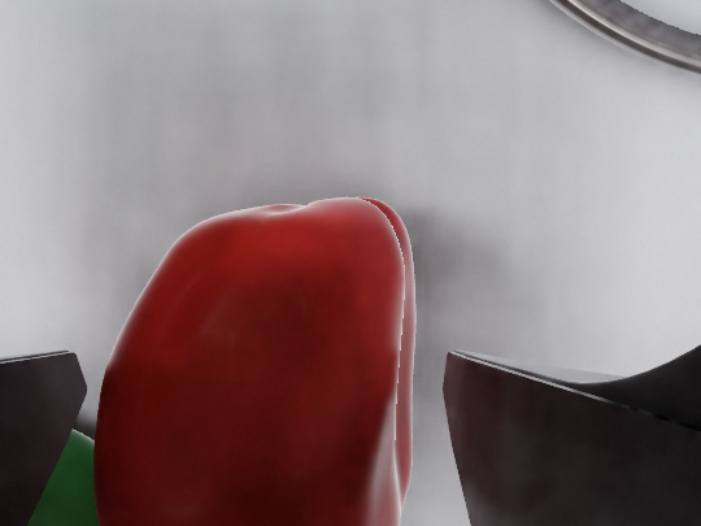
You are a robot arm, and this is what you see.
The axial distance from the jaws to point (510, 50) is 48 mm.
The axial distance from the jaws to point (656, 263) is 25 mm.
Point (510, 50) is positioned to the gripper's right.
